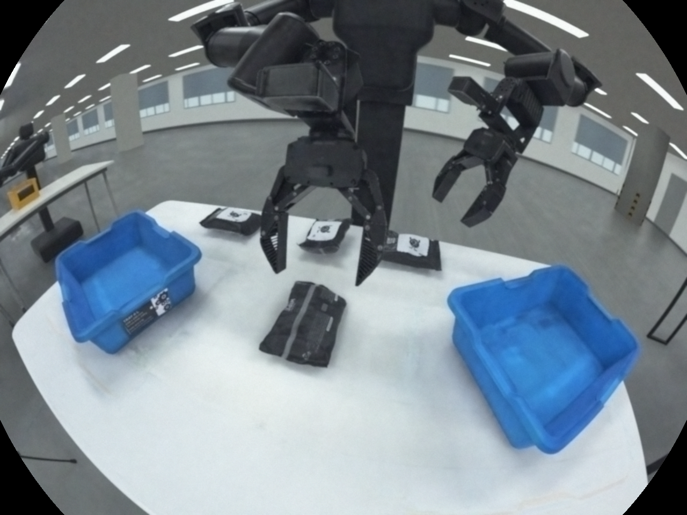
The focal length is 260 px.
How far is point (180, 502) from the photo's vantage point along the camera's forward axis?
0.460 ft

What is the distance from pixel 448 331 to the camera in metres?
0.356

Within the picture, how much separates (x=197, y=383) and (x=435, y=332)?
12.96 inches

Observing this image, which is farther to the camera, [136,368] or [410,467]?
[136,368]

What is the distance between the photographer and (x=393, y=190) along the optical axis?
87.9cm

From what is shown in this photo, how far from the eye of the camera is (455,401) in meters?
0.264

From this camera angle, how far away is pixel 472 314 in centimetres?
33.5

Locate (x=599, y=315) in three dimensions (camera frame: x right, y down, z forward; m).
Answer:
(0.451, 0.101, 0.295)

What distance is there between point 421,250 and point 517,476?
40.4 centimetres

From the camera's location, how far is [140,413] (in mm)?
208

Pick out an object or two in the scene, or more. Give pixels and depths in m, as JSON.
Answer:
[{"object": "black packet", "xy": [311, 338], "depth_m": 0.305}, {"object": "blue tray", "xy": [553, 341], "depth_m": 0.326}]

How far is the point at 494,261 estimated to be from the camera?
514 millimetres

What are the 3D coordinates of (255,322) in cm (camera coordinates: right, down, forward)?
(-12.6, 9.3, 35.2)

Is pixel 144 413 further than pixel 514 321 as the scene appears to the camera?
No

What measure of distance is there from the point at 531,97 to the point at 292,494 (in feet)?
2.011

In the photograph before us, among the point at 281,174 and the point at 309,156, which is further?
the point at 281,174

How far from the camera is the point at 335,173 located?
24.8 cm

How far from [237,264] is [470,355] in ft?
1.344
